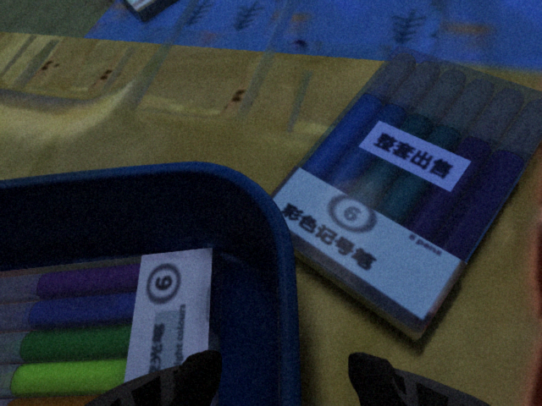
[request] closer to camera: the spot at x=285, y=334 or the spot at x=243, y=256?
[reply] spot at x=285, y=334
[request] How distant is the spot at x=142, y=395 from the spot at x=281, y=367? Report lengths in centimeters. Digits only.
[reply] 3.9
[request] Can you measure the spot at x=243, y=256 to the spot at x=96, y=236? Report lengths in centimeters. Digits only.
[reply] 8.0
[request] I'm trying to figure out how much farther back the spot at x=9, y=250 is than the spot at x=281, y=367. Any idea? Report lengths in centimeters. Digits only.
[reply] 10.0
